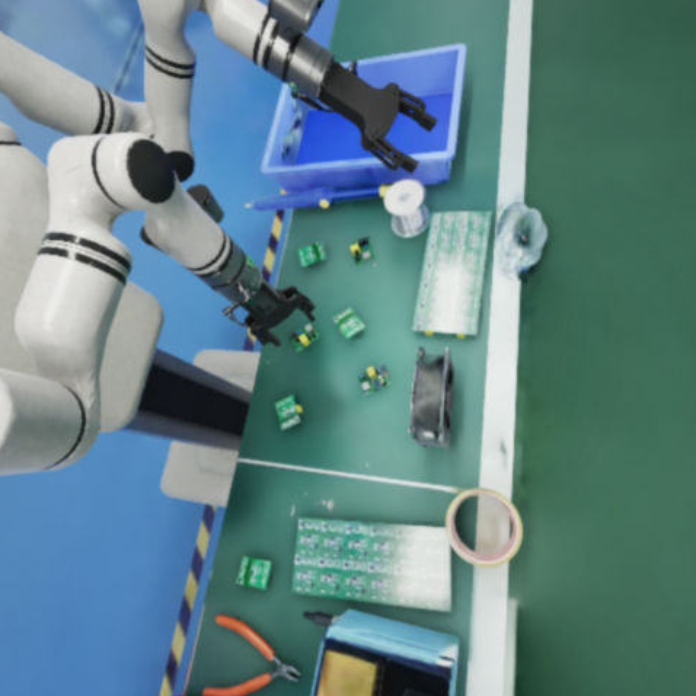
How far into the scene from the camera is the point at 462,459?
56.7 centimetres

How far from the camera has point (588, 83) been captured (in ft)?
2.409

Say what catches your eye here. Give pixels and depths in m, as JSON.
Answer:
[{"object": "orange handled pliers", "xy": [258, 682], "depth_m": 0.540}]

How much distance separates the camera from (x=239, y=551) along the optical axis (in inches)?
24.50

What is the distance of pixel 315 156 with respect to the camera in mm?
858

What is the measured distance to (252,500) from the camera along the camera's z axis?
0.645 meters

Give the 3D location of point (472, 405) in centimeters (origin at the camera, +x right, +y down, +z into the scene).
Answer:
(18.7, 8.8, 58.9)

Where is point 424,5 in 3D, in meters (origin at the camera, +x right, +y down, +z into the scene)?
(0.172, -0.746, 0.920)

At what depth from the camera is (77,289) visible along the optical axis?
1.000 feet

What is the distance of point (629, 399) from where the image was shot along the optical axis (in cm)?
53.7

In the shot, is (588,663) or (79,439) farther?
(588,663)

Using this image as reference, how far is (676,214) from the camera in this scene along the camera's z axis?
605 millimetres

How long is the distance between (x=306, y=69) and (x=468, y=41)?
53.4 centimetres

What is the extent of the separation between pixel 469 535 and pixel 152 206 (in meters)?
0.525

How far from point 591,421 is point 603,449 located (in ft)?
0.128

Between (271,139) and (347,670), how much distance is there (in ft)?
2.793

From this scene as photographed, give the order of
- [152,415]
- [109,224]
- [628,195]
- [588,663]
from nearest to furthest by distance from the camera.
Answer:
[109,224]
[588,663]
[628,195]
[152,415]

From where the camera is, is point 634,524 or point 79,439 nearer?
point 79,439
